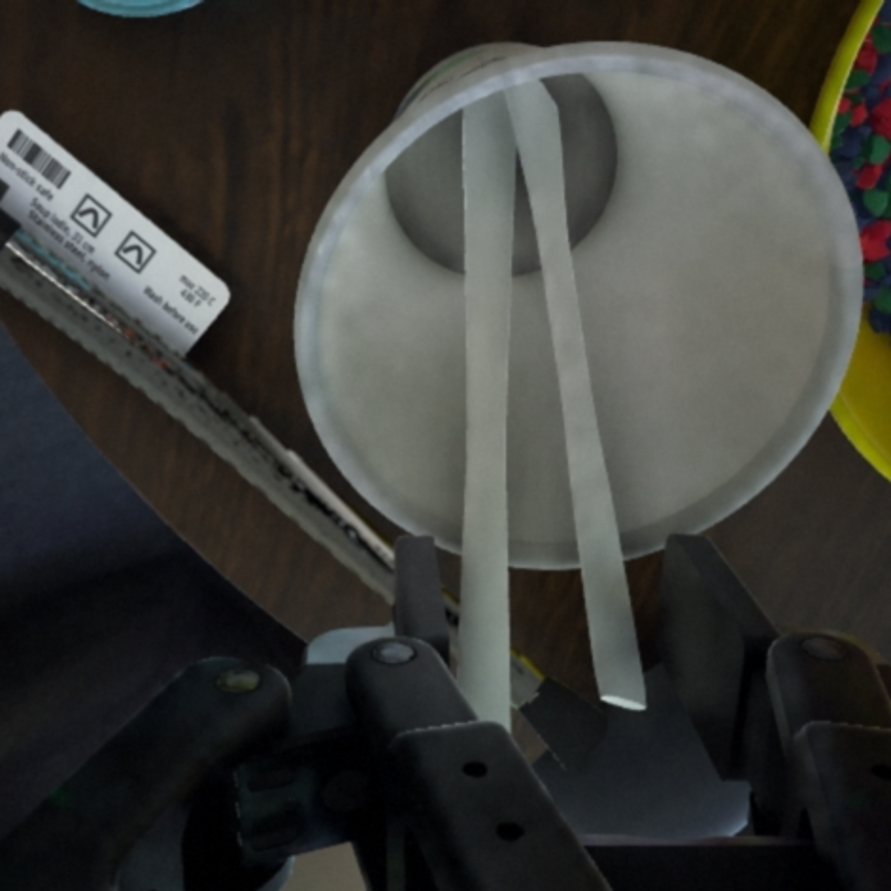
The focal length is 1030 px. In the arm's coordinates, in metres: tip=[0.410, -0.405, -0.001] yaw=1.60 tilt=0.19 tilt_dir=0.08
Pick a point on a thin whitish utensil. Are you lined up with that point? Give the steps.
Thin whitish utensil: at (586, 444)
Where the gripper would land: (523, 493)
Offset right in the image ≈ 0.010 m
Offset up in the image ≈ 0.014 m
Image right, in the arm's axes = (cos(yaw), sin(yaw)) = (cos(1.60), sin(1.60)) = (-0.029, 1.000)
Image up, in the arm's axes = (-sin(yaw), cos(yaw)) = (-1.000, -0.029)
Move = offset right × image right + offset up × image up = 0.010 × (-0.029, 1.000) + 0.014 × (-1.000, -0.029) = (-0.014, 0.010) m
Target = tip + move = (0.410, -0.405) + (-0.014, 0.010) = (0.396, -0.395) m
Length of the move = √((-0.014)² + 0.010²) = 0.017 m
Lined up (within 0.02 m)? 0.017 < 0.02, so yes
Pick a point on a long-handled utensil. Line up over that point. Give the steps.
Long-handled utensil: at (44, 199)
Where the gripper would land: (523, 493)
Offset right in the image ≈ -0.111 m
Offset up in the image ≈ 0.030 m
Image right, in the arm's axes = (cos(yaw), sin(yaw)) = (cos(1.60), sin(1.60)) = (-0.029, 1.000)
Image up, in the arm's axes = (-sin(yaw), cos(yaw)) = (-1.000, -0.029)
Move = offset right × image right + offset up × image up = -0.111 × (-0.029, 1.000) + 0.030 × (-1.000, -0.029) = (-0.027, -0.112) m
Target = tip + move = (0.410, -0.405) + (-0.027, -0.112) = (0.383, -0.517) m
Length of the move = √((-0.027)² + (-0.112)²) = 0.115 m
Lined up to begin with (within 0.02 m)? 0.115 ≥ 0.02, so no
